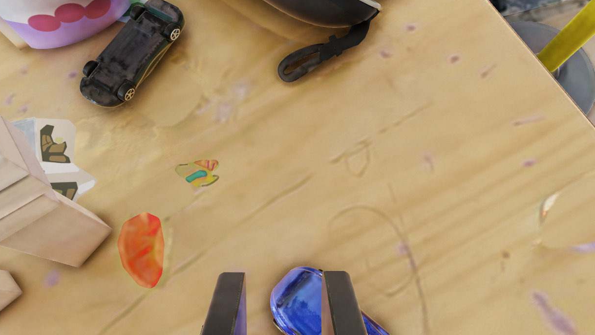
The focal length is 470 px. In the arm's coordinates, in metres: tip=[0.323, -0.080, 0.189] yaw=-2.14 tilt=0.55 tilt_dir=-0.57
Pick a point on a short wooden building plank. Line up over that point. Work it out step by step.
Short wooden building plank: at (26, 192)
Going straight down, the gripper lands at: (283, 314)
Gap right in the picture ≈ -0.083 m
Gap up in the picture ≈ 0.036 m
Picture right, in the arm's axes = (cos(yaw), sin(yaw)) = (cos(-2.14), sin(-2.14)) = (-0.539, -0.842)
Picture up, in the arm's axes = (-sin(yaw), cos(yaw)) = (0.842, -0.539)
Move = gap right × picture right + gap up × picture up = -0.083 × (-0.539, -0.842) + 0.036 × (0.842, -0.539) = (0.075, 0.050) m
Goal = tip + move = (0.323, -0.080) + (0.075, 0.050) = (0.398, -0.030) m
Distance to move = √(0.075² + 0.050²) = 0.090 m
Lined up already (within 0.02 m)? 0.090 ≥ 0.02, so no
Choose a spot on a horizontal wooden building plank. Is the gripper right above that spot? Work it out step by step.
Horizontal wooden building plank: at (19, 221)
Going straight down, the gripper lands at: (283, 314)
Gap right in the picture ≈ -0.093 m
Gap up in the picture ≈ 0.030 m
Picture right, in the arm's axes = (cos(yaw), sin(yaw)) = (cos(-2.14), sin(-2.14)) = (-0.539, -0.842)
Picture up, in the arm's axes = (-sin(yaw), cos(yaw)) = (0.842, -0.539)
Move = gap right × picture right + gap up × picture up = -0.093 × (-0.539, -0.842) + 0.030 × (0.842, -0.539) = (0.075, 0.062) m
Goal = tip + move = (0.323, -0.080) + (0.075, 0.062) = (0.398, -0.018) m
Distance to move = √(0.075² + 0.062²) = 0.097 m
Lined up (within 0.02 m)? 0.097 ≥ 0.02, so no
